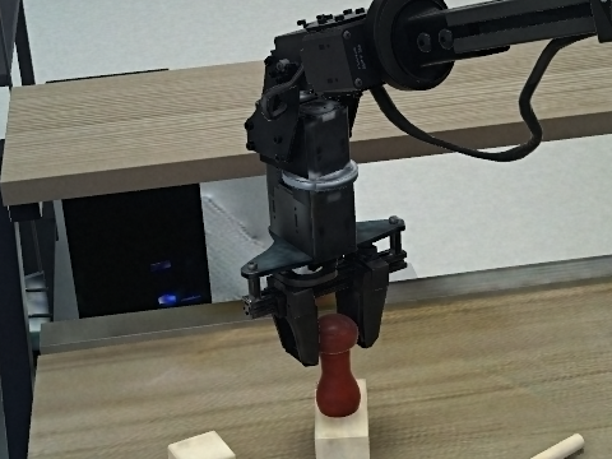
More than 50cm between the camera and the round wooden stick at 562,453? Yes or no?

Yes

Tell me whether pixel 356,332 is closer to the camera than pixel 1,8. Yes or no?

Yes

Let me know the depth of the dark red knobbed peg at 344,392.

Approx. 79.1cm

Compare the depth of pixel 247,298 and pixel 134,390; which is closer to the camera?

Pixel 247,298

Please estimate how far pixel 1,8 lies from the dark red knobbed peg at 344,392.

Approx. 183.0cm

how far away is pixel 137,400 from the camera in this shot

Approx. 88.7cm

